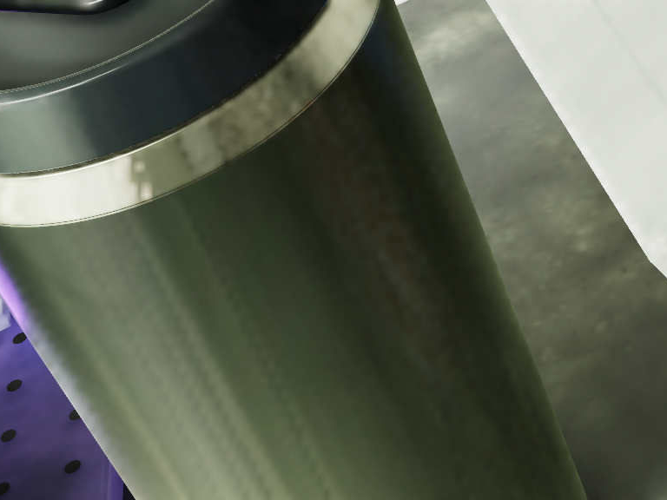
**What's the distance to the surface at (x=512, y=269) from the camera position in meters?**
0.494m

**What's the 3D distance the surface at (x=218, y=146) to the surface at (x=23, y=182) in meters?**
0.031m

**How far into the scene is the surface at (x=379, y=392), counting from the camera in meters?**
0.348m

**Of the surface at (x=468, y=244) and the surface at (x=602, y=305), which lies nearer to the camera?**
the surface at (x=468, y=244)

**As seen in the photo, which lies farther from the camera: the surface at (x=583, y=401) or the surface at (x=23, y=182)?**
the surface at (x=583, y=401)

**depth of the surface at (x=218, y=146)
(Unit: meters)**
0.312m

